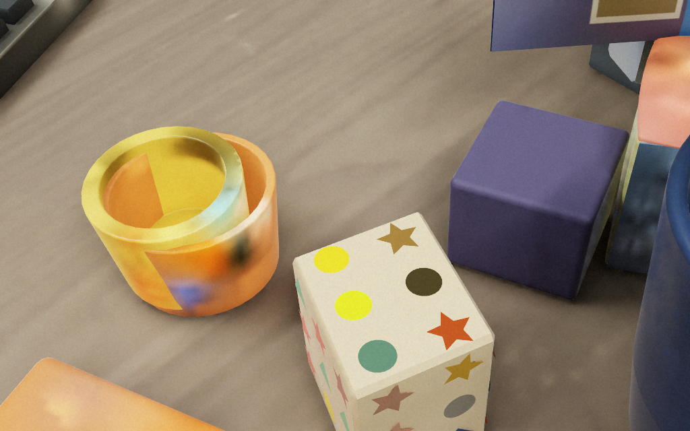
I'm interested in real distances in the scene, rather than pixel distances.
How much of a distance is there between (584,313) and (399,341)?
0.297 ft

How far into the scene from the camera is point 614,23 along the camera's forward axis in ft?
0.870

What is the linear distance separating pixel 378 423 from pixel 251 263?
0.079m

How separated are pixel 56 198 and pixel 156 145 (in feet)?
0.211

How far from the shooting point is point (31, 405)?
192mm

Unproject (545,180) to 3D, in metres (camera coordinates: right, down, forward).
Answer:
(0.061, -0.011, 0.254)

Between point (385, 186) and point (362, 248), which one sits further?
point (385, 186)

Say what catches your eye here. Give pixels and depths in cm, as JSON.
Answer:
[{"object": "purple toy block", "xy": [530, 162], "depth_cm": 26.0}, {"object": "patterned cream cube", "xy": [394, 339], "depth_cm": 20.6}, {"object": "orange toy cup", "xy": [193, 283], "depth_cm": 26.1}]

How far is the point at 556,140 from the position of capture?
26.6cm

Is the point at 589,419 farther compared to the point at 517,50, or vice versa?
the point at 517,50

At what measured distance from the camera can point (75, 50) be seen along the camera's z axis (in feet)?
1.264

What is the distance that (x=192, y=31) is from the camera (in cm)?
39.0

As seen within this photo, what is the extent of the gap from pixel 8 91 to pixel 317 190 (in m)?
0.154

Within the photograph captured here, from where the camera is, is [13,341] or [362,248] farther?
[13,341]

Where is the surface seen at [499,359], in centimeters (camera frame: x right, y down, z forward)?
(4.8, 4.5, 25.9)

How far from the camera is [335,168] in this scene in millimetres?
322

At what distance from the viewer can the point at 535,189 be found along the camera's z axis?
0.252 m

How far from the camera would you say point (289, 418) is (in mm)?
250
